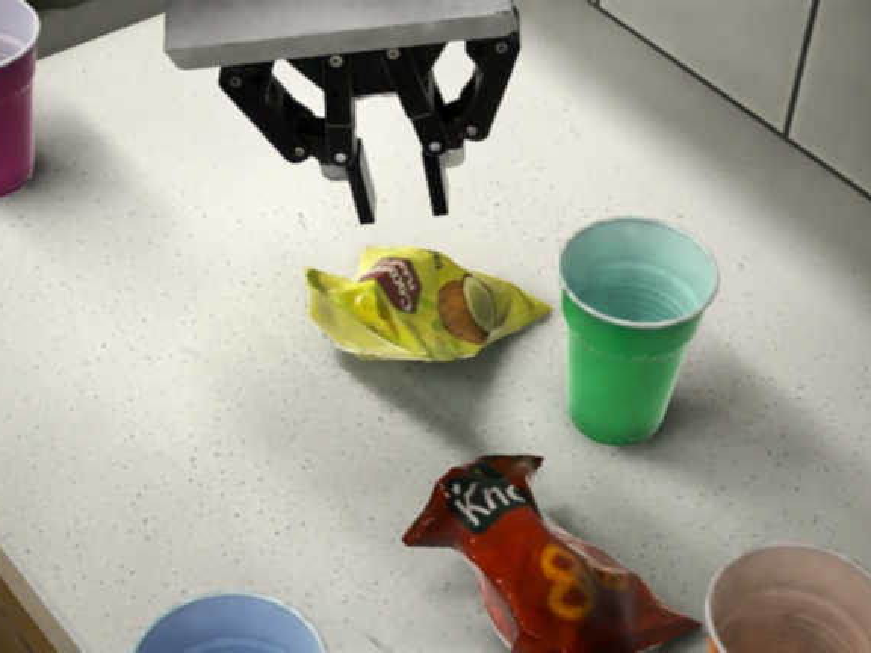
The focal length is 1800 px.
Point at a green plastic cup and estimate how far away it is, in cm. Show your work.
Position in the image: (611, 358)
Endpoints: (638, 216), (638, 442)
Size in pixels = 442 − 216 = 226 px
Real size ≈ 13.5 cm
Distance = focal length × real size / size in pixels = 1800 × 13.5 / 226 = 107.5 cm
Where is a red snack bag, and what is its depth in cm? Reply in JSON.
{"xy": [533, 588], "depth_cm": 92.5}
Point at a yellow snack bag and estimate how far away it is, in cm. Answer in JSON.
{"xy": [418, 284], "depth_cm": 108.2}
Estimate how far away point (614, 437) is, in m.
1.067
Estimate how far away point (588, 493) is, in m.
1.049
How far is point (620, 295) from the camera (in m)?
1.076
